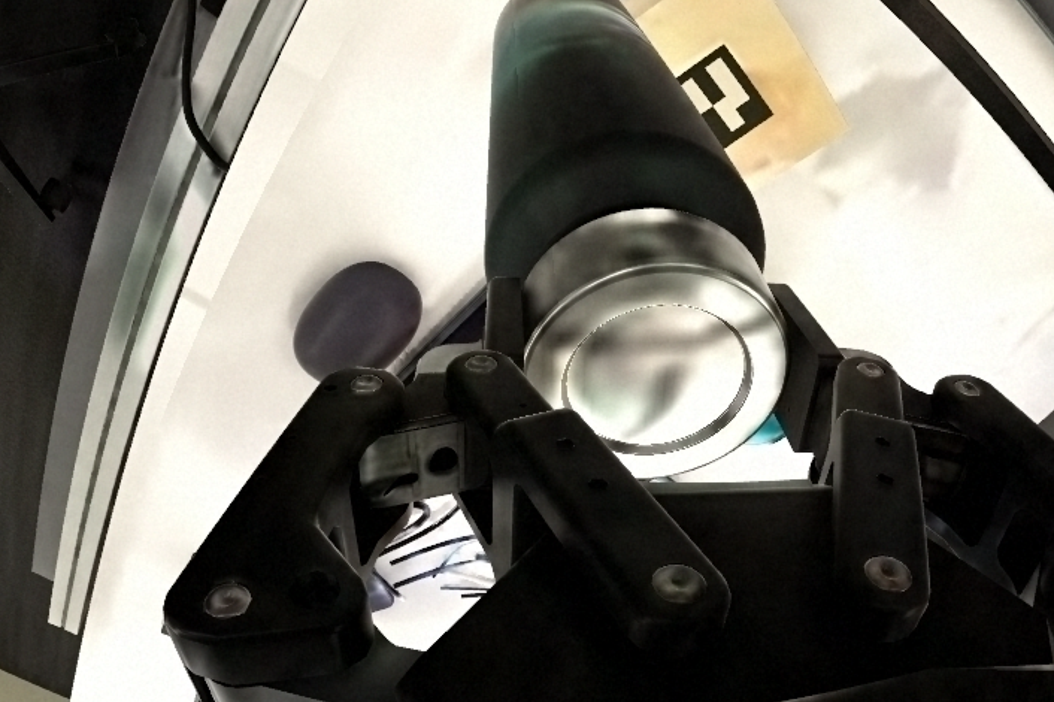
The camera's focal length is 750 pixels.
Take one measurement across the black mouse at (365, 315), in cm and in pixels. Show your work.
Physical size ≈ 10.8 cm
Edges: (307, 374), (405, 276)
Size in the image = √((405 - 307)² + (374 - 276)²) = 139 px
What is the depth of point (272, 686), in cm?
7.8
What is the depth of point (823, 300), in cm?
55.4
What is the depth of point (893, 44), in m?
0.42
